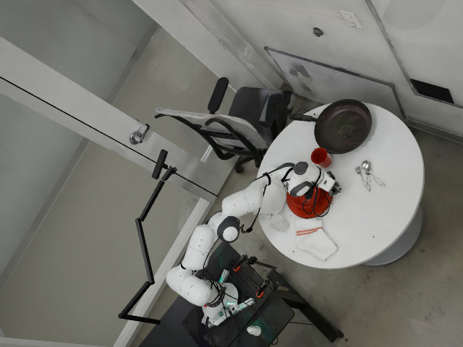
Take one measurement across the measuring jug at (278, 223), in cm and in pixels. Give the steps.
Real span: about 10.8 cm
Edges: (272, 215), (284, 231)
Span in pixels = sqrt((284 - 272)^2 + (231 - 215)^2) = 20 px
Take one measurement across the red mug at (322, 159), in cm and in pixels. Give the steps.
Real span: about 11.7 cm
Edges: (313, 150), (329, 166)
Span in pixels = sqrt((329 - 313)^2 + (166 - 150)^2) = 23 px
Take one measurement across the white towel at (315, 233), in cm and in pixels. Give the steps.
Real span: about 19.9 cm
Edges: (315, 217), (317, 257)
Span in pixels = sqrt((317 - 315)^2 + (257 - 217)^2) = 40 px
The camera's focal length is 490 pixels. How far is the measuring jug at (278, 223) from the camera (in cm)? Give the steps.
Distance = focal length * real span / span in pixels = 490 * 10.8 / 20 = 264.6 cm
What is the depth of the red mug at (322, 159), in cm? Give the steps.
Distance = focal length * real span / span in pixels = 490 * 11.7 / 23 = 249.3 cm
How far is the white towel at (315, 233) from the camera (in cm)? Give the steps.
Distance = focal length * real span / span in pixels = 490 * 19.9 / 40 = 243.8 cm
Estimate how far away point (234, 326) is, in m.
2.496
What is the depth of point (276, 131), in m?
2.965
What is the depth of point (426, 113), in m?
2.861
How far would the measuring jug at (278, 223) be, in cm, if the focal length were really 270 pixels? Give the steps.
Distance = focal length * real span / span in pixels = 270 * 10.8 / 20 = 145.8 cm
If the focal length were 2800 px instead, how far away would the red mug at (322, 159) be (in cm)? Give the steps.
Distance = focal length * real span / span in pixels = 2800 * 11.7 / 23 = 1424.3 cm
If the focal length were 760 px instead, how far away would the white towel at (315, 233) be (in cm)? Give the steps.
Distance = focal length * real span / span in pixels = 760 * 19.9 / 40 = 378.1 cm
